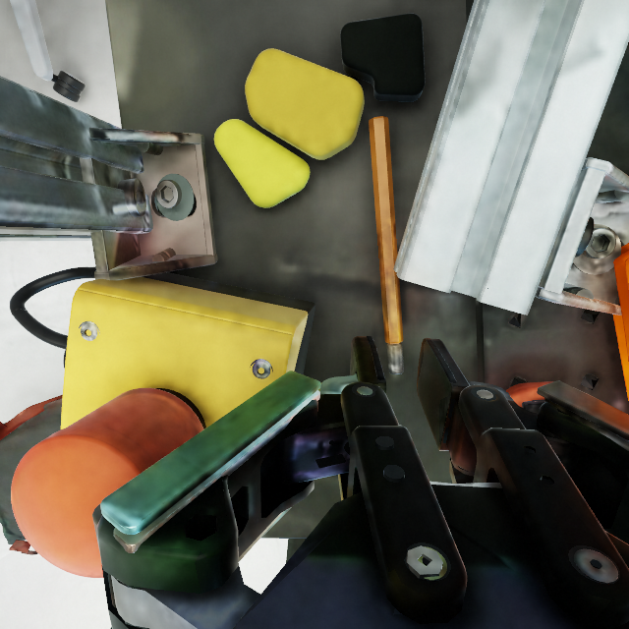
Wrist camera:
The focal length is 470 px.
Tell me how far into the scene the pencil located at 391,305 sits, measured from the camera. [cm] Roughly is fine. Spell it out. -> Nineteen centimetres
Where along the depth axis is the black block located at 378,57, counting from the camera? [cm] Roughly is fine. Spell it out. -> Sixteen centimetres
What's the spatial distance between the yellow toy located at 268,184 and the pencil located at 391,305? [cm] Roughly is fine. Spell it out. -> Seven centimetres
